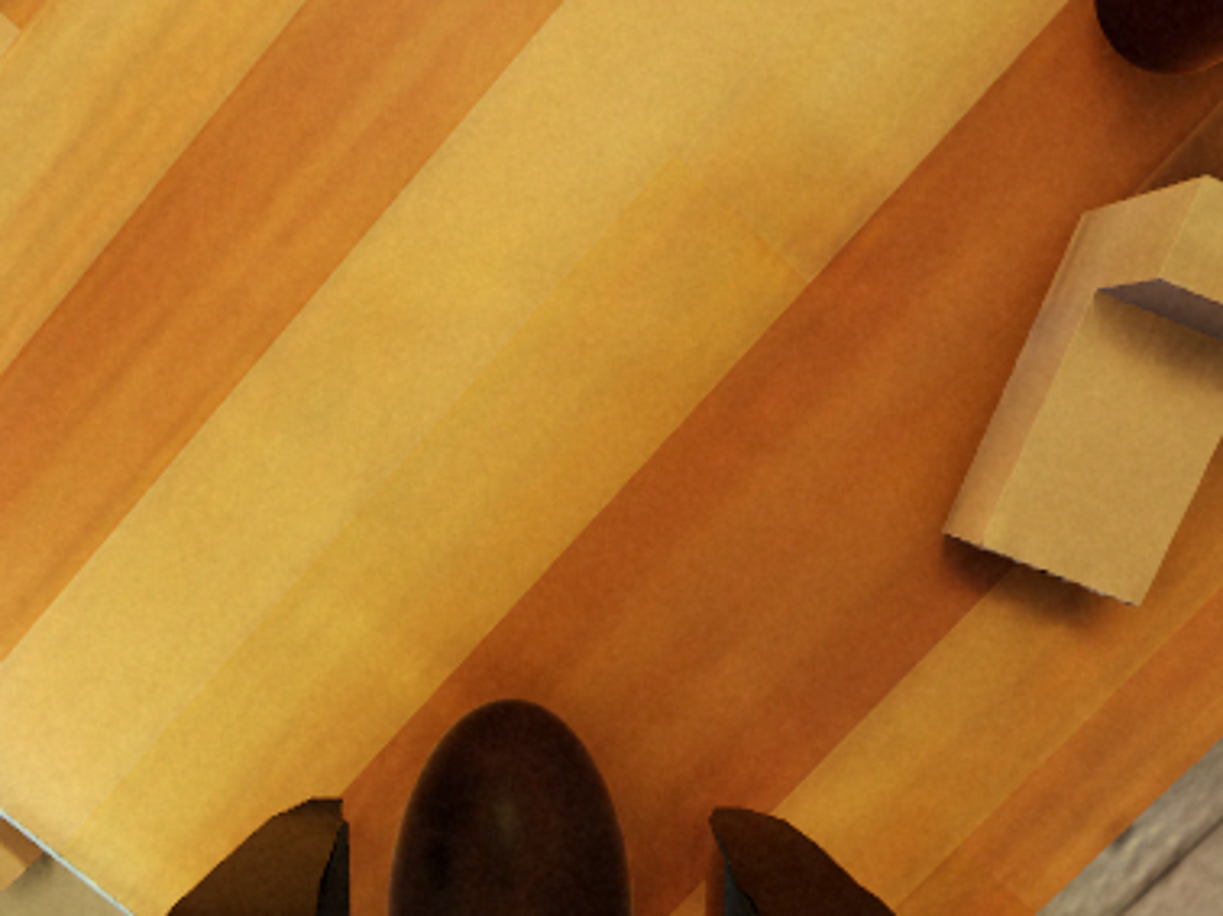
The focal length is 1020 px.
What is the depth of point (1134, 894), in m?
0.172
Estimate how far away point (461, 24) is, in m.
0.162
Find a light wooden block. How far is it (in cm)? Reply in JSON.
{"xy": [1101, 370], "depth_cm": 15.5}
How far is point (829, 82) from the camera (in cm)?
16.4
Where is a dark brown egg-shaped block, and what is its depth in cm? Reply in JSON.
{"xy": [486, 810], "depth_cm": 14.7}
